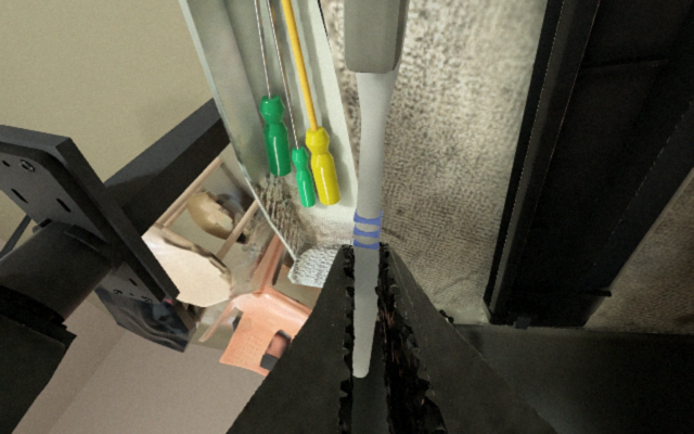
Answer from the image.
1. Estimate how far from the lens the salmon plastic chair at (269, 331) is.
I'd say 1.519 metres.
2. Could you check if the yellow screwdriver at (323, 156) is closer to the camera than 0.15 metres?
No
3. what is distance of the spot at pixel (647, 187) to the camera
That's 0.097 metres.
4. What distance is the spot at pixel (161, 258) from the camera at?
It's roughly 1.001 metres from the lens.
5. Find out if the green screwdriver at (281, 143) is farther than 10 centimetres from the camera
Yes
